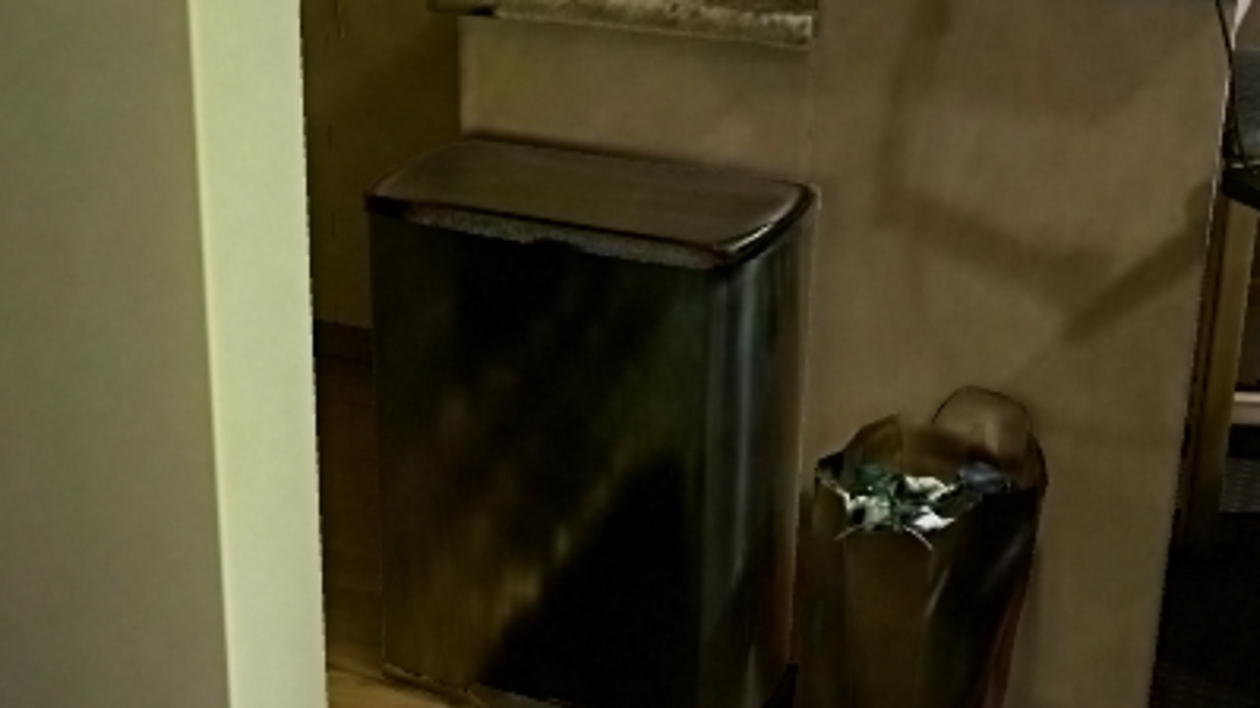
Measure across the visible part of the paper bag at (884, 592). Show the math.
Real size ≈ 24.8 cm
Opposite edges: (805, 578), (1019, 617)
Apparent size = √((1019 − 805)² + (617 − 578)²) = 218 px
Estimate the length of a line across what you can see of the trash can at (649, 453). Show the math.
Real size ≈ 51.1 cm
Opposite edges: (376, 437), (801, 463)
Apparent size = √((801 − 376)² + (463 − 437)²) = 426 px
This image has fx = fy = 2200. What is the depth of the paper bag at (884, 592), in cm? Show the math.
Distance = focal length × real size ÷ apparent size = 2200 × 24.8 ÷ 218 = 250.3 cm
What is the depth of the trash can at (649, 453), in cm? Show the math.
Distance = focal length × real size ÷ apparent size = 2200 × 51.1 ÷ 426 = 263.9 cm
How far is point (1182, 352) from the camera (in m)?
2.480
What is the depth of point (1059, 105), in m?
2.437
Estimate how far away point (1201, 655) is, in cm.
285.1
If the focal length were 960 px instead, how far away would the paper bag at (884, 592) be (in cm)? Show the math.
Distance = focal length × real size ÷ apparent size = 960 × 24.8 ÷ 218 = 109.2 cm
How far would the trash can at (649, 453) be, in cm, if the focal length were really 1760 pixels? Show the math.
Distance = focal length × real size ÷ apparent size = 1760 × 51.1 ÷ 426 = 211.1 cm
